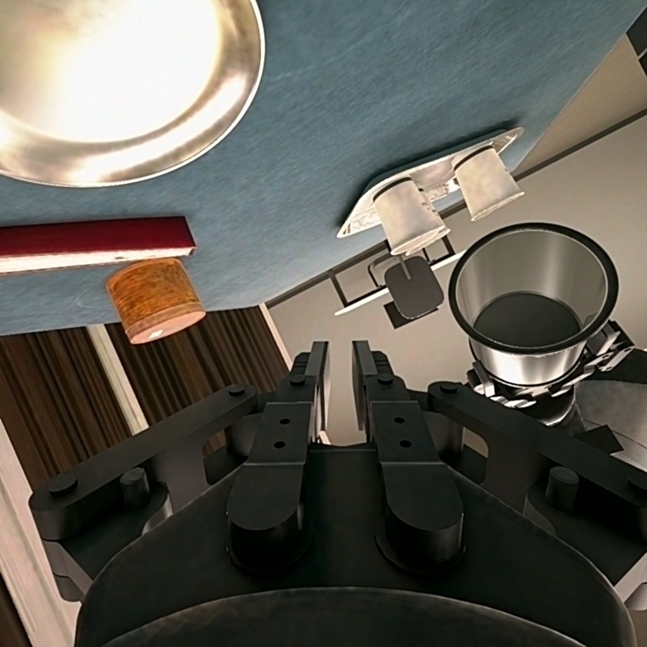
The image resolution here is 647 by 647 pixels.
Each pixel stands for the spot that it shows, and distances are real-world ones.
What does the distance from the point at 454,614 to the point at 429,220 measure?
469 mm

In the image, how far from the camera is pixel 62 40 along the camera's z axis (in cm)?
14.0

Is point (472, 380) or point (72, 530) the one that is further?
point (472, 380)

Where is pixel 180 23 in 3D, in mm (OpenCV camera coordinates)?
(-61, -127, 155)

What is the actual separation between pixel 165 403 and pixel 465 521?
1.071 meters

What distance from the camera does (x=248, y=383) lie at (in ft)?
3.916

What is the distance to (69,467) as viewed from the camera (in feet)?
1.972

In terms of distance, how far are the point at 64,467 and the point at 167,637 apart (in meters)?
0.722

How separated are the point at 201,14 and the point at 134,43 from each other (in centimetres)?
3.1

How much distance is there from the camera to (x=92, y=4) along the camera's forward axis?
13.4 centimetres

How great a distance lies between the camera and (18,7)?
124 mm

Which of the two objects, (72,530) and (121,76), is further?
(121,76)

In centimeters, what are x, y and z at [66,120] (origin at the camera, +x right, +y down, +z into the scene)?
(-12.3, -9.7, 17.5)

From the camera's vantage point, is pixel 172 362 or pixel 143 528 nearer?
pixel 143 528

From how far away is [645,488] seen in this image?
68 millimetres

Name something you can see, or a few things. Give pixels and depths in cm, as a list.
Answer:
- dark cylindrical container [527,341]: 29.8 cm
- silver tray [441,184]: 62.6 cm
- paper cup [402,207]: 45.6 cm

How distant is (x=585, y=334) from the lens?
0.659 ft

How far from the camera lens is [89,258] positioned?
268mm
